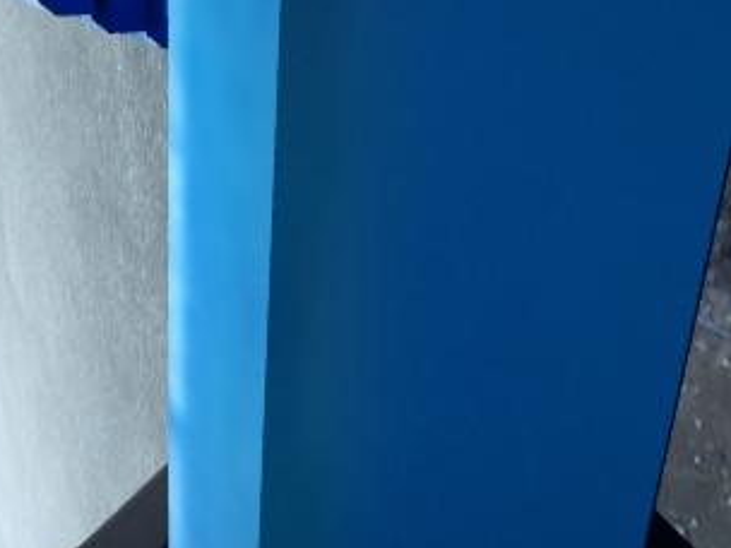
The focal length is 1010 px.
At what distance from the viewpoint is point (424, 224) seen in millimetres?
51

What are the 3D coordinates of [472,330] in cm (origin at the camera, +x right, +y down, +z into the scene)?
(0.6, 0.3, 5.3)

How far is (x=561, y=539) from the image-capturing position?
57mm

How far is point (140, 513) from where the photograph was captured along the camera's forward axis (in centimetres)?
8.8

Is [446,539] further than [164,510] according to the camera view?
No

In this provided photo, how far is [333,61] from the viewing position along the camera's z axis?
1.91 inches

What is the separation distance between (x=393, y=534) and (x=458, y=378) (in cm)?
1.1

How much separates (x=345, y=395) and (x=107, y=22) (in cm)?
56.9

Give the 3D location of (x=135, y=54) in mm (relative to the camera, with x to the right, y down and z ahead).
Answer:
(-421, -404, 1854)

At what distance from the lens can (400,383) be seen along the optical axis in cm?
5.5

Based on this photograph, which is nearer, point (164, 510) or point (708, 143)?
point (708, 143)

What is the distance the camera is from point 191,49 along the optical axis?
0.055m

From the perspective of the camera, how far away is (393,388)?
0.180 ft

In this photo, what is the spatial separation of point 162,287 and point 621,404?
1.926 m

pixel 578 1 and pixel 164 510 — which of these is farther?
pixel 164 510

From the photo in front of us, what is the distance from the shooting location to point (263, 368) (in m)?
0.056

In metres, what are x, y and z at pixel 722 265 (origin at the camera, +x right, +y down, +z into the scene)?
(0.251, -0.006, 0.702)

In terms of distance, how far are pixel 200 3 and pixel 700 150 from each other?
0.088 feet

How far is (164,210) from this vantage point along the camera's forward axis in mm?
1846
